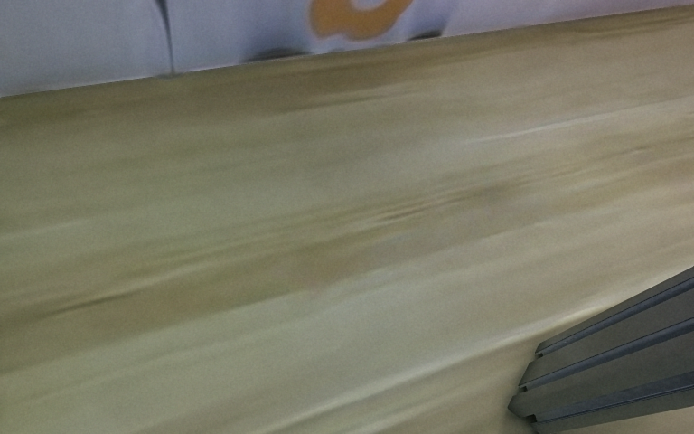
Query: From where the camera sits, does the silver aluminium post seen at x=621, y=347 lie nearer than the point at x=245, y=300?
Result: yep
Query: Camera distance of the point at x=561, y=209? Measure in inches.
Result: 17.0 inches
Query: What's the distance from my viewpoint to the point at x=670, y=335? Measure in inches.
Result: 9.2 inches
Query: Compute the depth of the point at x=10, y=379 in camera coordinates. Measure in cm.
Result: 29.9 centimeters
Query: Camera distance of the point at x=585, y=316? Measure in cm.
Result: 38.8 centimeters
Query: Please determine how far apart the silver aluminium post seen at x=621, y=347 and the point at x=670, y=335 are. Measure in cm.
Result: 2.7 centimeters
